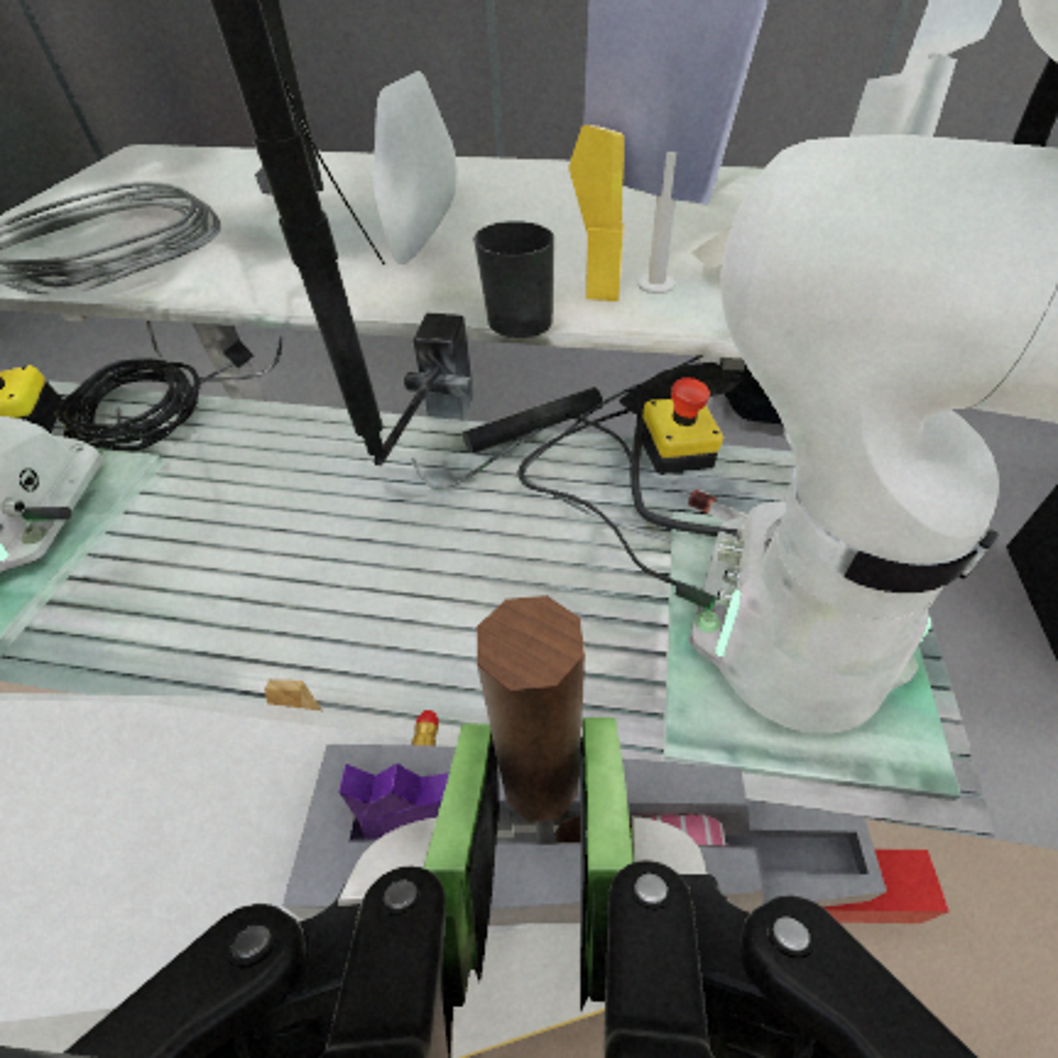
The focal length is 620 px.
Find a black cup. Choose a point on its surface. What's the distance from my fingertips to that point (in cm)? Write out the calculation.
Where the fingertips would meet: at (539, 756), depth ≈ 13.4 cm
Black cup: at (515, 246), depth ≈ 73.9 cm
Ahead = object depth - fingertip depth = 73.9 - 13.4 = 60.5 cm
Right of the fingertips ≈ -5.4 cm
Down from the fingertips ≈ -38.8 cm
Straight-line distance = √(ahead² + right² + down²) = √(60.5² + (-5.4)² + (-38.8)²) = 72.1 cm
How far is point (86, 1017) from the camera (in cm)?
16.7
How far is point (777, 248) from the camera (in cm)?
26.1
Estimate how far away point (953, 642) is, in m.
1.43
